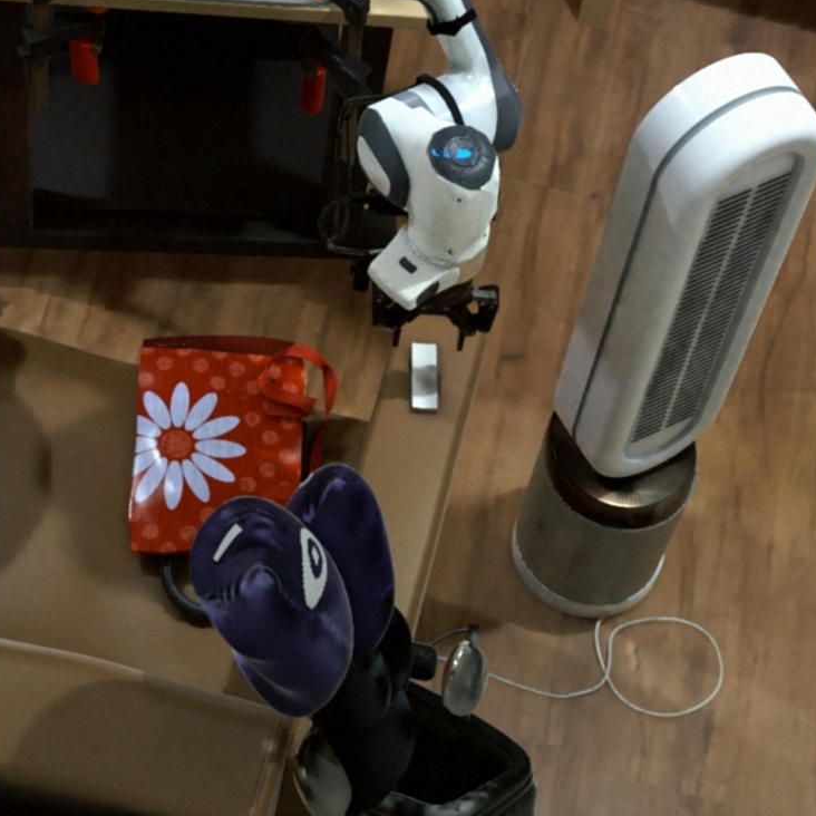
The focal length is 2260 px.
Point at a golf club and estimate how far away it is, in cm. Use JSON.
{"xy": [288, 585], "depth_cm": 199.9}
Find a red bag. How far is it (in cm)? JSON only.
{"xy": [250, 425], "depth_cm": 274.7}
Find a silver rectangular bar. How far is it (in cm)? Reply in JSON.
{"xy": [427, 355], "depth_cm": 261.8}
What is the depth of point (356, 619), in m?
2.122
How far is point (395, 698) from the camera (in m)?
2.170
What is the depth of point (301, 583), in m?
2.014
